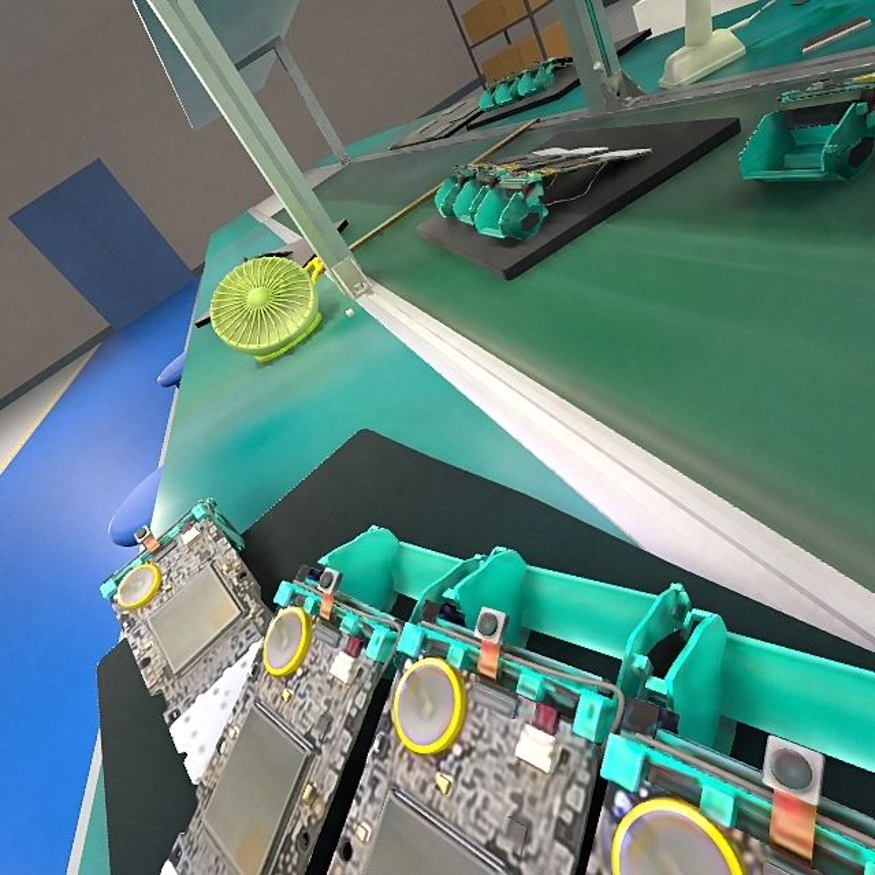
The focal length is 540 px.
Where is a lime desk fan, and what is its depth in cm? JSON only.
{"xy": [267, 315], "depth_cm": 68.8}
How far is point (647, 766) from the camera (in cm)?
11.6
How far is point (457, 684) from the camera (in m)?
0.151
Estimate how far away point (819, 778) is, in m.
0.093
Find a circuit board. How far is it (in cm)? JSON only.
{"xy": [522, 197], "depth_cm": 50.5}
